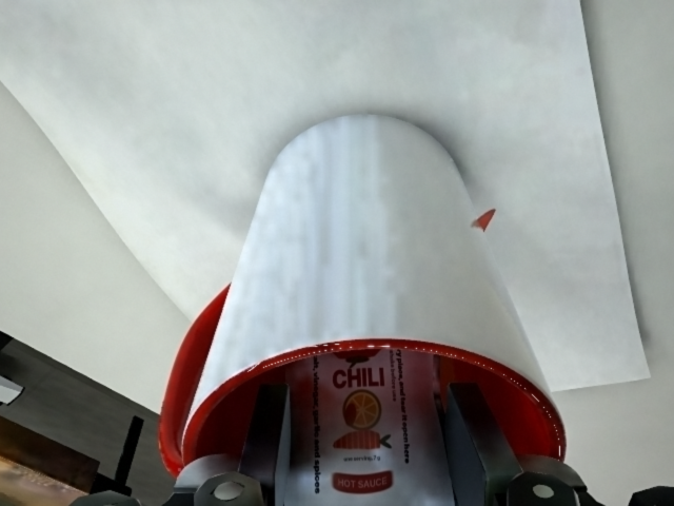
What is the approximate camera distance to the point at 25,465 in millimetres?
588

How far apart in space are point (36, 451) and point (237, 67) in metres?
0.57

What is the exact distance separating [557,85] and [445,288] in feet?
0.34

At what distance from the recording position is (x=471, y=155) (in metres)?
0.21

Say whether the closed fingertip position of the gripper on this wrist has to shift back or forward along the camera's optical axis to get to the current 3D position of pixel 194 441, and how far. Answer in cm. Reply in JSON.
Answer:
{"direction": "back", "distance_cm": 1.9}

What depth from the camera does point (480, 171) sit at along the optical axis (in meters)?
0.21

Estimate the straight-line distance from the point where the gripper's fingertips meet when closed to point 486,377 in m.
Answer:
0.04

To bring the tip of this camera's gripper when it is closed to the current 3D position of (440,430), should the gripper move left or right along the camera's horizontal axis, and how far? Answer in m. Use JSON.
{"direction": "right", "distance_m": 0.018}

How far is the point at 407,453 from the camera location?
0.459 ft

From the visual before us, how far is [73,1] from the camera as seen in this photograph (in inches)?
6.90

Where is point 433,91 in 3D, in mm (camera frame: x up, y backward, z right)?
(55, -196, 33)

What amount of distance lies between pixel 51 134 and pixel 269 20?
3.44 inches

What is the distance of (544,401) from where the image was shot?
118mm

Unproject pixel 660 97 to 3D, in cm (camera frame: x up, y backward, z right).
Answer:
(5.4, -20.0, 11.2)

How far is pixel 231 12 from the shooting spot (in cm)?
17.9

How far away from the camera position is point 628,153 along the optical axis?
0.699ft

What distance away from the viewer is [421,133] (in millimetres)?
196

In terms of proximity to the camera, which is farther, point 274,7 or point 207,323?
point 207,323

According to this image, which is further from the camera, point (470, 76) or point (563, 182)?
point (563, 182)

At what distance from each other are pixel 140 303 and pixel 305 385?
137 mm

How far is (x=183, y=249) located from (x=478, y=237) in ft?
0.42

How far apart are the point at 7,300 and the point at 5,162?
7.4 cm

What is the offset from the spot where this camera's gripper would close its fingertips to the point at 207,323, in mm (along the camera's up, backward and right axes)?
(16, -65, -55)

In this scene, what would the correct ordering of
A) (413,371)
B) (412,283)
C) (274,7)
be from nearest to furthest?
(412,283) → (413,371) → (274,7)

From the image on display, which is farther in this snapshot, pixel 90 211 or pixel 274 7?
pixel 90 211

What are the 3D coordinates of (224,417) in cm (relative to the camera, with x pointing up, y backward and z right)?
(-4.4, -15.5, -3.0)

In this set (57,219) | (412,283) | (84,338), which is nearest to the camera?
(412,283)
